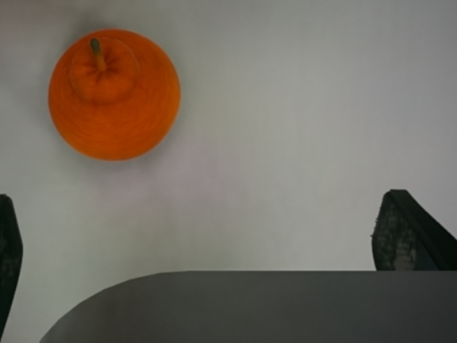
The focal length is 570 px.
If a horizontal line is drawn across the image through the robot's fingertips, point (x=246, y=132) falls above it.
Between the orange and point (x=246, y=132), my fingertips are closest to the orange.
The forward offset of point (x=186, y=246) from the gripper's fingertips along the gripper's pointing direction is 15.0 centimetres.
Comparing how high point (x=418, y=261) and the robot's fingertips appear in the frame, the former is lower.
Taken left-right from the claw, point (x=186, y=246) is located 0.3 centimetres to the left.
